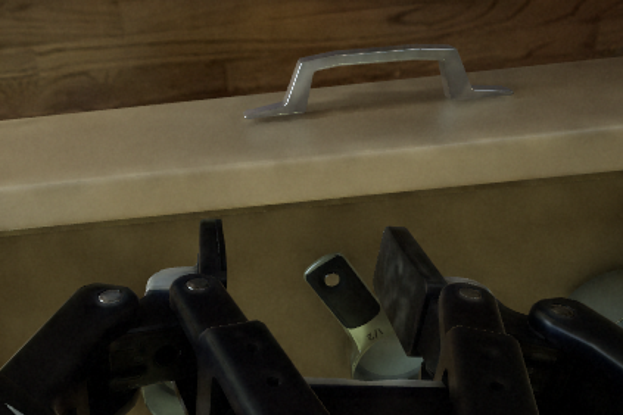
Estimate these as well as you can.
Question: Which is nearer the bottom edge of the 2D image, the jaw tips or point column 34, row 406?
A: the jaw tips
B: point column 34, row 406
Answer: B

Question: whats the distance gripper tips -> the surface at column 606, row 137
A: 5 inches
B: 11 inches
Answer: A

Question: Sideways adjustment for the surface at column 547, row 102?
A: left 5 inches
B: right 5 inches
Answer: B

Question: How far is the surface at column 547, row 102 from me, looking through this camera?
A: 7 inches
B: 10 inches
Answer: B

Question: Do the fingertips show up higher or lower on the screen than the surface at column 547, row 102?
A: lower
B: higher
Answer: A

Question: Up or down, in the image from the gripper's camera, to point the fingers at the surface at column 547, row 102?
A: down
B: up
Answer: B

